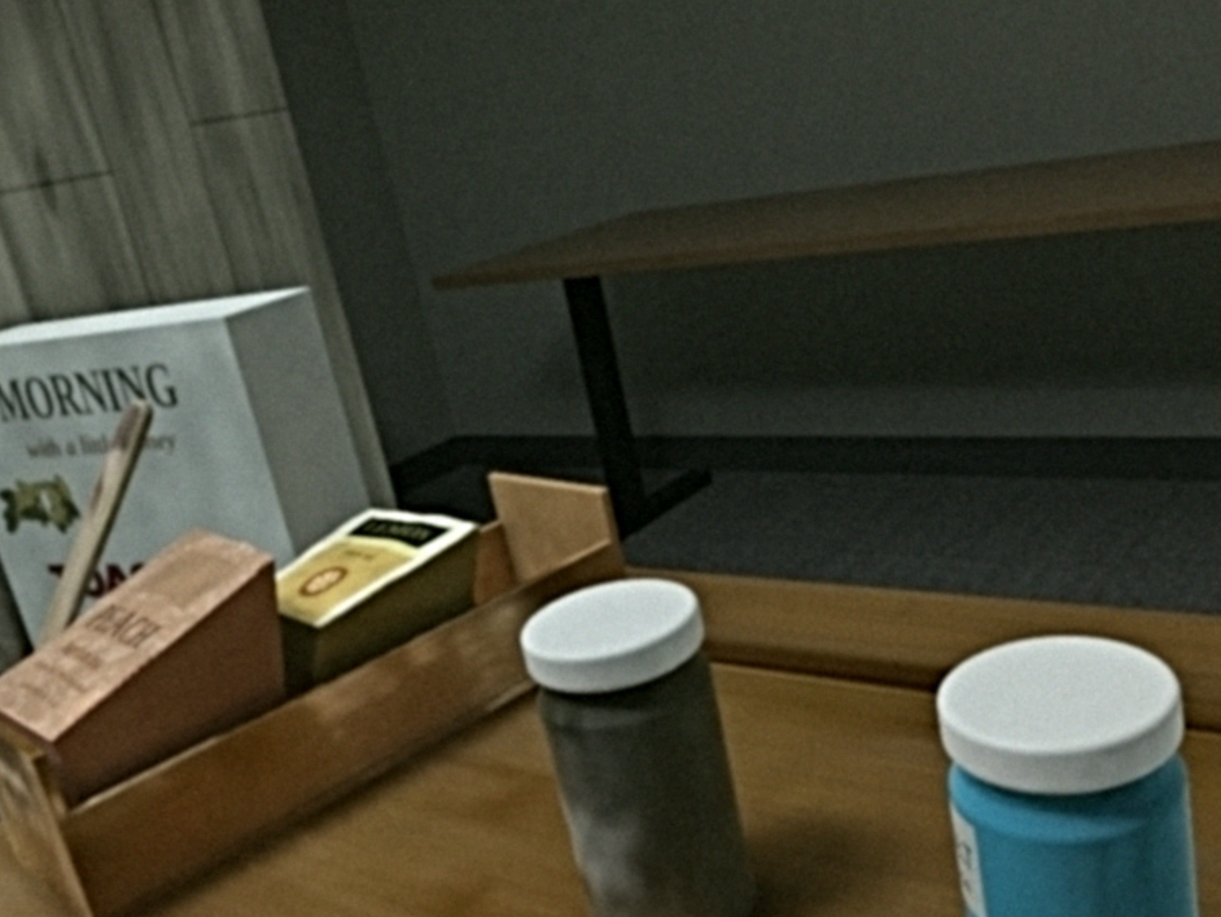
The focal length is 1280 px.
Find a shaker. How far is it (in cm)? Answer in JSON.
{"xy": [640, 849], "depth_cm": 29.6}
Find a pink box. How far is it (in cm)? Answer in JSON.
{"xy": [192, 634], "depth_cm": 37.5}
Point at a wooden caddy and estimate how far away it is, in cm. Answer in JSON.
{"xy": [393, 714], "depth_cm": 42.8}
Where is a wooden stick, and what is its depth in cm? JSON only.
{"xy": [131, 437], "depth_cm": 49.6}
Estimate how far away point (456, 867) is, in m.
0.365
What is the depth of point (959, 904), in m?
0.309
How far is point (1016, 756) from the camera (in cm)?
21.5
